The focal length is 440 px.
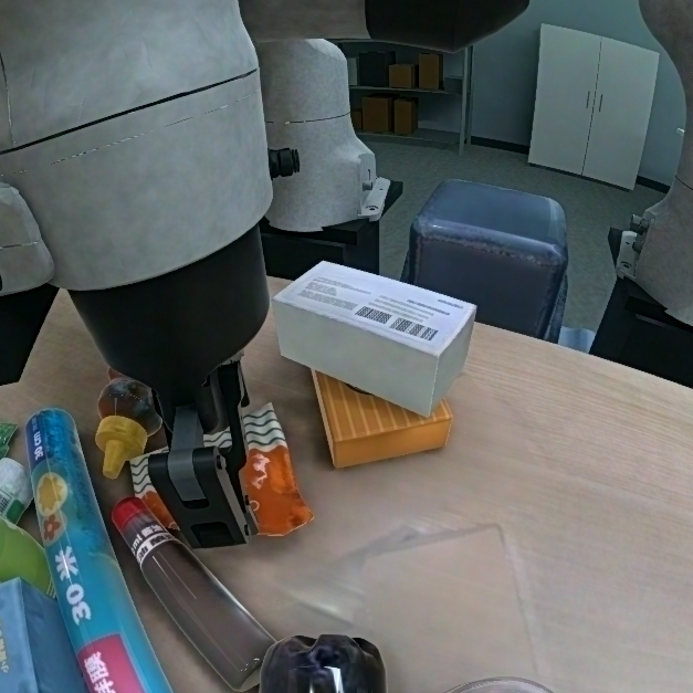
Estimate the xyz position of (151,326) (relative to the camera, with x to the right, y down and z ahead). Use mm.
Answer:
(-61, -7, 127)

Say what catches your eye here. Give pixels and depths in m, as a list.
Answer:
- white box [426, 350]: 0.247 m

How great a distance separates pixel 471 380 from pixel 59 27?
34.4cm

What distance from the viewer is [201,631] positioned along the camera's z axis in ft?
0.571

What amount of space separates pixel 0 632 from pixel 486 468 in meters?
0.312

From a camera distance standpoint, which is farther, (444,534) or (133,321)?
(444,534)

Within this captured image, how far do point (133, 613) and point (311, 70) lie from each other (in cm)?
51.8

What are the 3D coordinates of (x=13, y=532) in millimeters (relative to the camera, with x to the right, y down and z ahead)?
(-197, 104, 187)

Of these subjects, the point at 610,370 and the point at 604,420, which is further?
the point at 610,370

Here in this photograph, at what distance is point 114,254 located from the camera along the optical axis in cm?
10.1

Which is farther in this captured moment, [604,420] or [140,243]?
[604,420]

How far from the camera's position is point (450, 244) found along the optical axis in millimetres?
521

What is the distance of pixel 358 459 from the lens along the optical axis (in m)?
0.285

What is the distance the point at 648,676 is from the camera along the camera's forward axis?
15.9 centimetres

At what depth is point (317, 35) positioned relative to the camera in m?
0.149

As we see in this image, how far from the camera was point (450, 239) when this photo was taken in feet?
1.700

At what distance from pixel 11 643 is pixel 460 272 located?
0.562m

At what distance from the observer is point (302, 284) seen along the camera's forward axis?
1.015 ft
